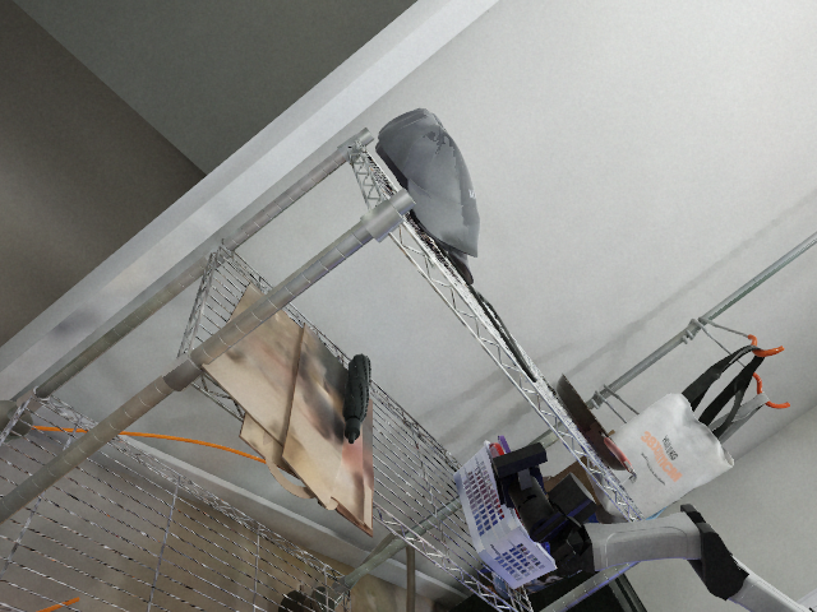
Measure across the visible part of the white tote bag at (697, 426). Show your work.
Real size ≈ 23.2 cm
Edges: (676, 394), (726, 470)
Size in the image = √((726 − 676)² + (470 − 394)²) = 91 px
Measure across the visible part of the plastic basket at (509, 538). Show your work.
Real size ≈ 27.4 cm
Edges: (464, 464), (529, 581)
Size in the image = √((529 − 464)² + (581 − 464)²) = 134 px
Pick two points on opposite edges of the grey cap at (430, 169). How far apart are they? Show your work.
Real size ≈ 24.1 cm
Edges: (404, 113), (472, 256)
Size in the image = √((472 − 404)² + (256 − 113)²) = 158 px
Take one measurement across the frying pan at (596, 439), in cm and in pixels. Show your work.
Real size ≈ 22.6 cm
Edges: (556, 382), (623, 470)
Size in the image = √((623 − 556)² + (470 − 382)²) = 111 px
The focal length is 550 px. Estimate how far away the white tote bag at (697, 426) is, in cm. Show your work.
Depth = focal length × real size ÷ size in the image = 550 × 23.2 ÷ 91 = 140.2 cm
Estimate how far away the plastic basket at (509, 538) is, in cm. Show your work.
Depth = focal length × real size ÷ size in the image = 550 × 27.4 ÷ 134 = 112.5 cm
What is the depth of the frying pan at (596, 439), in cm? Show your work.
Depth = focal length × real size ÷ size in the image = 550 × 22.6 ÷ 111 = 112.0 cm
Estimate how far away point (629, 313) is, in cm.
176.4
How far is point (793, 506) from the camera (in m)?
2.35
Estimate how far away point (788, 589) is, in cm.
219.7
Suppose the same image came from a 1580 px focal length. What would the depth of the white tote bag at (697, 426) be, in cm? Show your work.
Depth = focal length × real size ÷ size in the image = 1580 × 23.2 ÷ 91 = 402.8 cm
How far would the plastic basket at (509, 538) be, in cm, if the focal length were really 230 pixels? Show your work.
Depth = focal length × real size ÷ size in the image = 230 × 27.4 ÷ 134 = 47.0 cm
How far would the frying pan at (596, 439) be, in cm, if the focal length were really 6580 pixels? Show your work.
Depth = focal length × real size ÷ size in the image = 6580 × 22.6 ÷ 111 = 1339.7 cm
